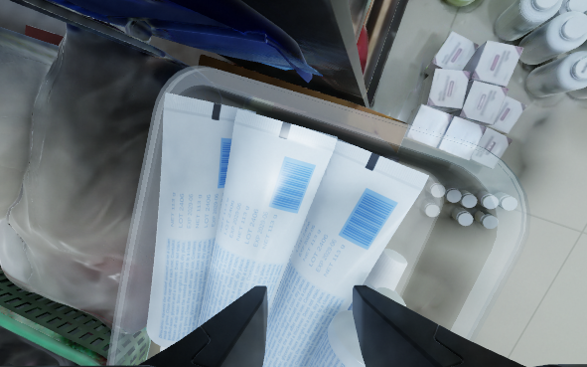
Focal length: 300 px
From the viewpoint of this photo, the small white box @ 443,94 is 83.4 cm away.
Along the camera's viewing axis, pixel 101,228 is 19.4 cm out.
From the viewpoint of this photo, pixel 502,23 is 90.9 cm away.
